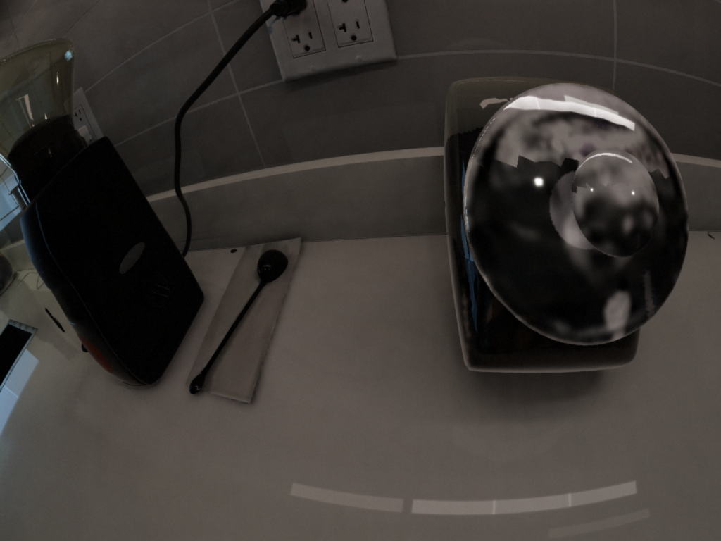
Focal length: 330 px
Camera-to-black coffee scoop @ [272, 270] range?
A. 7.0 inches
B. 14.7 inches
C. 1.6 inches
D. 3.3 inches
B
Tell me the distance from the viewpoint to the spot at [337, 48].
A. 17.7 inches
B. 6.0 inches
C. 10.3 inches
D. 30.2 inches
C
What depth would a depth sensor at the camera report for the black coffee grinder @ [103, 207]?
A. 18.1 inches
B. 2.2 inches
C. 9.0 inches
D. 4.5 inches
C
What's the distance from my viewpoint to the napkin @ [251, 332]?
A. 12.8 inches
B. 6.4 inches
A
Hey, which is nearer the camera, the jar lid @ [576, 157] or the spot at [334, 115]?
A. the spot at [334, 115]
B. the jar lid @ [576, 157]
B
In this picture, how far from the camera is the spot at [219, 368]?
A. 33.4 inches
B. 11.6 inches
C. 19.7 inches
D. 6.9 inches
B
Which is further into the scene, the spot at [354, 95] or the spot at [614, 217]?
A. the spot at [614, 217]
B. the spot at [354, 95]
B
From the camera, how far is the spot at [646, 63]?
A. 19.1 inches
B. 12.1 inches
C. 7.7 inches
C
